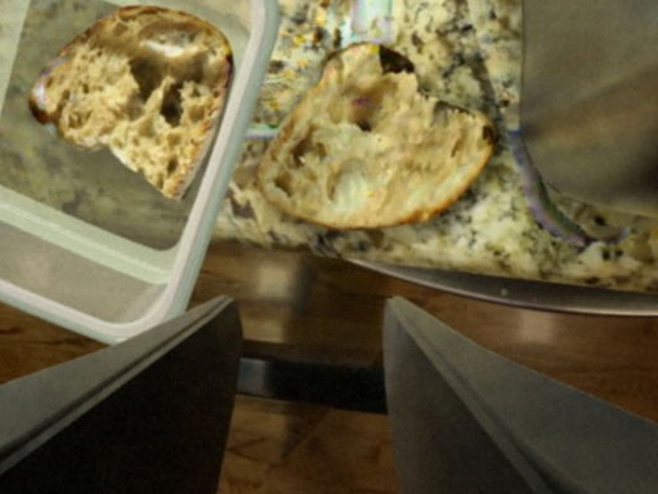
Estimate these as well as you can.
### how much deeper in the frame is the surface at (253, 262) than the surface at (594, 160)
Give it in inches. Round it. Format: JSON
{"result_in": 42}

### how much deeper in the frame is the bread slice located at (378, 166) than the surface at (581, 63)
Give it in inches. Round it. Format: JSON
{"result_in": 4}

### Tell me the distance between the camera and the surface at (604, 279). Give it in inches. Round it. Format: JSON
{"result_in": 10}

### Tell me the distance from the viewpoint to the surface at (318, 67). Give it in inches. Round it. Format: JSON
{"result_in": 10}

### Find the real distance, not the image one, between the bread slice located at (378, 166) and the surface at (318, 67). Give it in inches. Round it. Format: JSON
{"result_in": 2}

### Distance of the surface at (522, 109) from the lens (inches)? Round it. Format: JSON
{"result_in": 9}

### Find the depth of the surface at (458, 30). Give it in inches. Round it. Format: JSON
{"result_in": 10}

